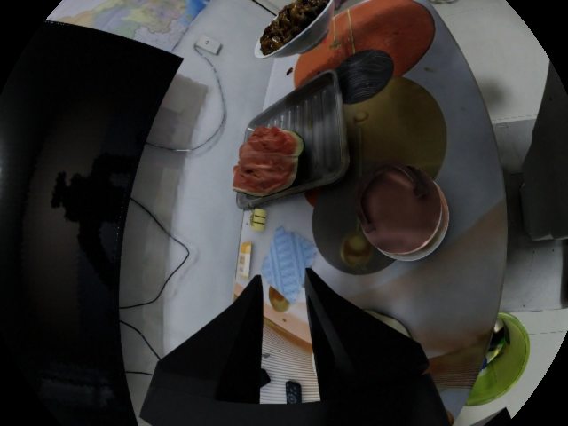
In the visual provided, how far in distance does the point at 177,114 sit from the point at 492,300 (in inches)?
34.68

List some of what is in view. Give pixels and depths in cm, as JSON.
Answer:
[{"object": "small packet", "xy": [247, 252], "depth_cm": 52.6}, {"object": "blue cloth", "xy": [287, 266], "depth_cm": 42.5}, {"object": "yellow binder clip", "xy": [255, 222], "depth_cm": 49.6}]

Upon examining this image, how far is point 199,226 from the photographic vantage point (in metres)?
0.648

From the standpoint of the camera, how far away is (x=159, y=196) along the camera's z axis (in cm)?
56.2

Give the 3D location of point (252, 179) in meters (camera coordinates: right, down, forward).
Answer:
(-0.069, -0.073, 0.457)

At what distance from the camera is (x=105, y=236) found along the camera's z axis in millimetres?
357

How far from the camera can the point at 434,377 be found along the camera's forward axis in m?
0.175

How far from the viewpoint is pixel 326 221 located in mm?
381

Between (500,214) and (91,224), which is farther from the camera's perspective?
(91,224)

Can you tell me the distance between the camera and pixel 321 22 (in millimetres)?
205

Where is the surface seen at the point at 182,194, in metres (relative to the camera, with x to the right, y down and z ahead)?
(-0.320, -0.057, 0.614)

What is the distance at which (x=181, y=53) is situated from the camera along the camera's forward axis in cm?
59.2

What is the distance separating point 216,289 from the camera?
669 mm

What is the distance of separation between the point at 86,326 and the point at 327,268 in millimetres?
566

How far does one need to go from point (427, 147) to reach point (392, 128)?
0.242ft

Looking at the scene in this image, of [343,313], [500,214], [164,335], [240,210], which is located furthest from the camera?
[240,210]

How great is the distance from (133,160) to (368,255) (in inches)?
21.29

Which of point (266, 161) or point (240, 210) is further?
point (240, 210)
